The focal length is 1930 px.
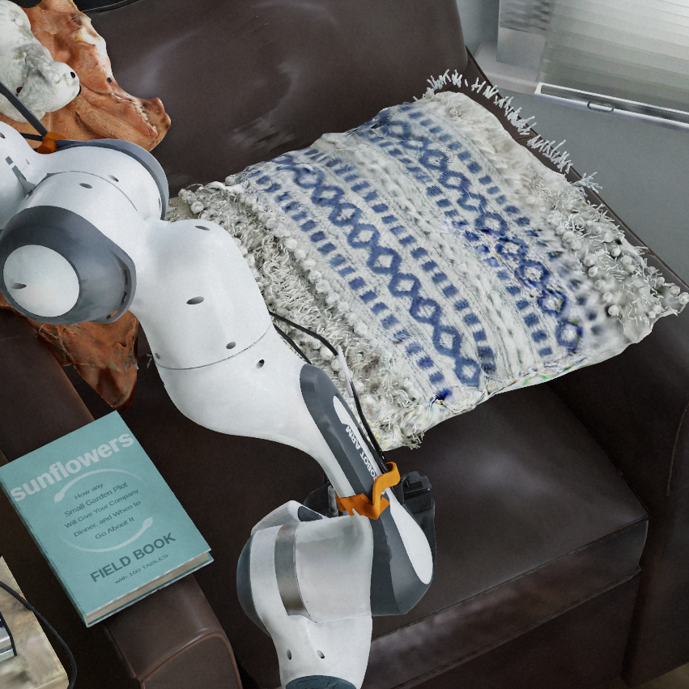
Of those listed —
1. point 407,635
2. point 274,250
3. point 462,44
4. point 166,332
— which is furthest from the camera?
point 462,44

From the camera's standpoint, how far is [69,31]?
2.446 m

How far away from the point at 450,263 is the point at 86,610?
1.825 ft

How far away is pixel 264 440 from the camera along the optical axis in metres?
2.457

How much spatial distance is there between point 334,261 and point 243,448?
37.1 cm

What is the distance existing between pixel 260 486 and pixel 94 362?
0.263 meters

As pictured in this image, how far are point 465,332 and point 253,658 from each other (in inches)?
19.10

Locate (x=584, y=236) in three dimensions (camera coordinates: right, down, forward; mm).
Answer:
(280, -125, 2252)

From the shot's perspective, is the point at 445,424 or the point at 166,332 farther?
the point at 445,424

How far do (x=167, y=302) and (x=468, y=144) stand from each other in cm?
76.1

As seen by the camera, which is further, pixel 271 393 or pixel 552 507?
pixel 552 507

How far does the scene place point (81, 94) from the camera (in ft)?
7.926

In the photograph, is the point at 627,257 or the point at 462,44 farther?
the point at 462,44

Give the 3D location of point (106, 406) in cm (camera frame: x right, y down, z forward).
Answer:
(-31.6, 8.2, 257.1)

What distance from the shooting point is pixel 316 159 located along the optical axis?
7.671ft

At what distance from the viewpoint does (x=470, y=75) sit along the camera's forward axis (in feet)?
8.859

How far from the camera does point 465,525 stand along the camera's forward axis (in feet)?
7.818

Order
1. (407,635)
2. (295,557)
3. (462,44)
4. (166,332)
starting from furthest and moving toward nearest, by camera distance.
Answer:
(462,44) > (407,635) > (295,557) > (166,332)

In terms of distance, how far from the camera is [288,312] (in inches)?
84.24

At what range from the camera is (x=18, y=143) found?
1.686 metres

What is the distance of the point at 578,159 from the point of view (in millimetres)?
3059

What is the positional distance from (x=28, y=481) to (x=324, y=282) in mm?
408

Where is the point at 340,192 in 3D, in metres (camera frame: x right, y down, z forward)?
(-0.005, -0.178, 2.258)
